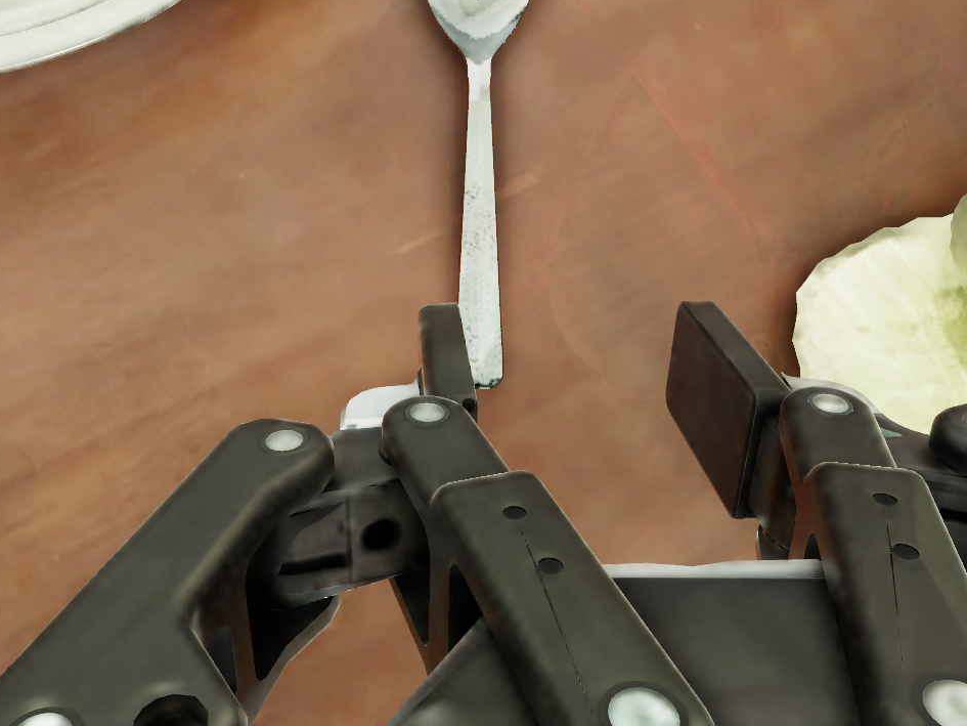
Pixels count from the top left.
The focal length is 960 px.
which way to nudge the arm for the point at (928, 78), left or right right
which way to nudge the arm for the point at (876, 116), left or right right
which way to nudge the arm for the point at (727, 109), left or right right
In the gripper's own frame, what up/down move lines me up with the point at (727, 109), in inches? 0.8 inches up
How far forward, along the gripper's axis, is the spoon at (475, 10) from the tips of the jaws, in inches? 4.1 inches
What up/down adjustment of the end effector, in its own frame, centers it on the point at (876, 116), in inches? 0.7 inches up
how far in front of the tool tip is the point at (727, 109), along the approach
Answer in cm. 9.3 centimetres
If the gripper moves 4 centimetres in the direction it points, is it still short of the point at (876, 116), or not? yes
